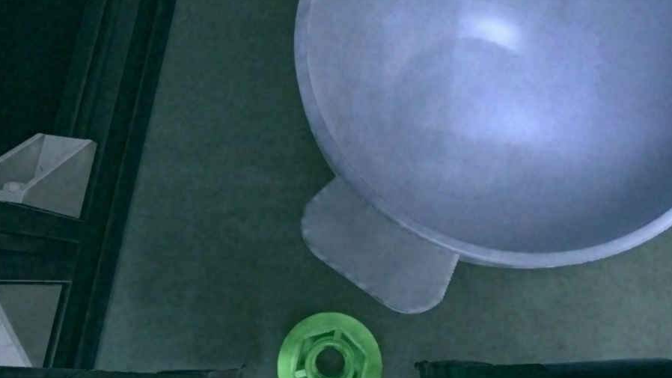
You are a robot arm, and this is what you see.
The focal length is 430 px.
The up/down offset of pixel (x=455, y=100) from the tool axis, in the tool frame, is 9.3 cm up.
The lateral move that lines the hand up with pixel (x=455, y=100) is 4.7 cm to the right.
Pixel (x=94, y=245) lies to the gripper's left.
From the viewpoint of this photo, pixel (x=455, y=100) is 16.6 cm away.
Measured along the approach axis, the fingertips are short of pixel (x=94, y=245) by 2.4 cm.
